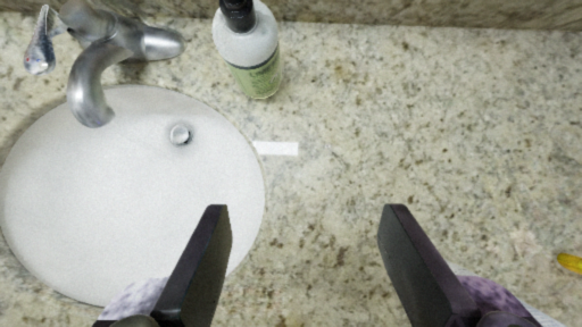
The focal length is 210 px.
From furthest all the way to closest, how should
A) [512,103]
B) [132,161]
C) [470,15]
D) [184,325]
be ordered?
[132,161] > [512,103] > [470,15] > [184,325]

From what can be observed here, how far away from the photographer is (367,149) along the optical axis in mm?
323

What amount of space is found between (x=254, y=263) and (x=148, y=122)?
0.391 meters

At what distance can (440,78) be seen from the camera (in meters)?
0.328

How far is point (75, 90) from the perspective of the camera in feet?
0.786

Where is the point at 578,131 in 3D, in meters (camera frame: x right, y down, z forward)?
(0.444, -0.050, 0.326)

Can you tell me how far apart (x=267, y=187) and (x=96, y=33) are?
281 mm

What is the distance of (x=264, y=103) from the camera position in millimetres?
325

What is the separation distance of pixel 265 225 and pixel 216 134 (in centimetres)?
25.5

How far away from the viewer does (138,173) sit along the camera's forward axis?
0.464 metres

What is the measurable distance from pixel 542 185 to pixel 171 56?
604 mm

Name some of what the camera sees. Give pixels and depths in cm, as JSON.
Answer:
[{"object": "green soap bottle", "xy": [265, 76], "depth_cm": 25.1}]

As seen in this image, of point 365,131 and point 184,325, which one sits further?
point 365,131

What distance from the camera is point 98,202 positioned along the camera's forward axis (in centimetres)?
43.2

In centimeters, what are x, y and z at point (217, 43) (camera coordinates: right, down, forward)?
(-7.2, -11.8, 20.7)

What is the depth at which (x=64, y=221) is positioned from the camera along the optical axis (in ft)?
1.296

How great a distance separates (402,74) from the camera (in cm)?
32.8

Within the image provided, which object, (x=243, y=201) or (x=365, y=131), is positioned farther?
(x=243, y=201)
